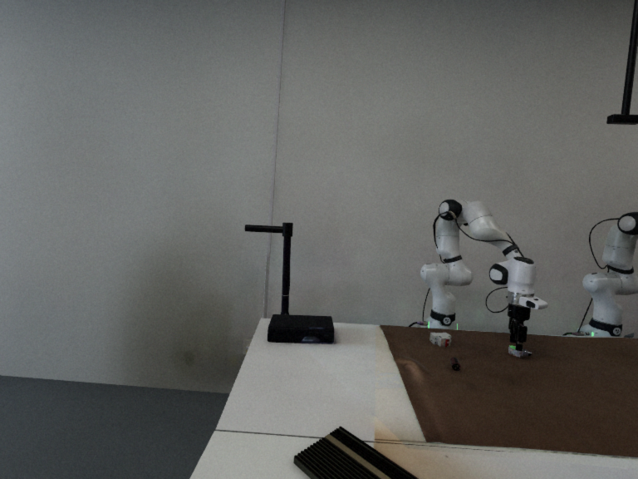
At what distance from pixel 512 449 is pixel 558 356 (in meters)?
0.733

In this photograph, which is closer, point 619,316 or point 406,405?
point 406,405

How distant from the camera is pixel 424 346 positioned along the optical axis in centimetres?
131.9

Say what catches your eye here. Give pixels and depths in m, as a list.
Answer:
- black case (288, 327): 1.310 m

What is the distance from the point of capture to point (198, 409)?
6.721 ft

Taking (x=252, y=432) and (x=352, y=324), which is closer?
(x=252, y=432)

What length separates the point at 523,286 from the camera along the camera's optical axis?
121.5cm

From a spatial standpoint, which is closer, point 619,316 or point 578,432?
point 578,432

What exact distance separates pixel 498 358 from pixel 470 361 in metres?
0.131

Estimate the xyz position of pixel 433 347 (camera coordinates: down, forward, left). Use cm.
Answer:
(43.9, 131.6, -46.6)

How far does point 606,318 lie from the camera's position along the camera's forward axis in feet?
5.231

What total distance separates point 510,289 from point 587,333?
816 mm

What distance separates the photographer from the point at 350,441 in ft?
2.397

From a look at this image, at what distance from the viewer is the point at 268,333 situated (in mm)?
1296

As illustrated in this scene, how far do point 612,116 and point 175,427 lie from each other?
2515 millimetres

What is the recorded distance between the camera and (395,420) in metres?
0.838

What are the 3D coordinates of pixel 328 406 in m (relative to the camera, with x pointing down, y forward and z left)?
(0.457, 0.886, -0.026)

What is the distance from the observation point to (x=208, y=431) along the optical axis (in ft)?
6.084
